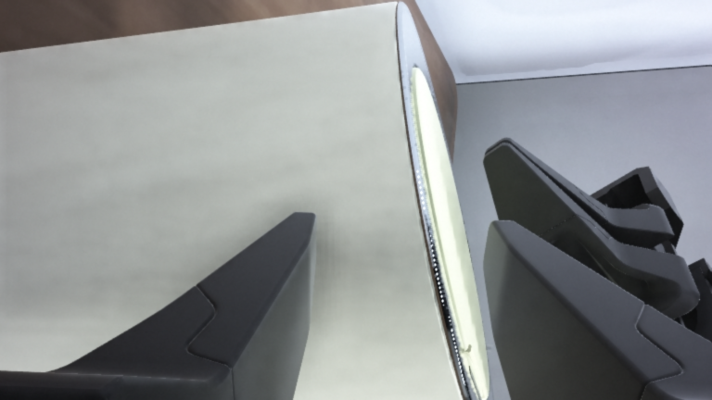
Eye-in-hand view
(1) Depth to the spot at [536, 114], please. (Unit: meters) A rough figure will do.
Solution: 0.93 metres
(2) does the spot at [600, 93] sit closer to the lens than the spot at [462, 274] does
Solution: no
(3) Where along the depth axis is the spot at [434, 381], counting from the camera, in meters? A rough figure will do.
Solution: 0.12 metres
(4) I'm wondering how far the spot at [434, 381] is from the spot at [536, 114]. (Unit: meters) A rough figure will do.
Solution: 0.87 metres
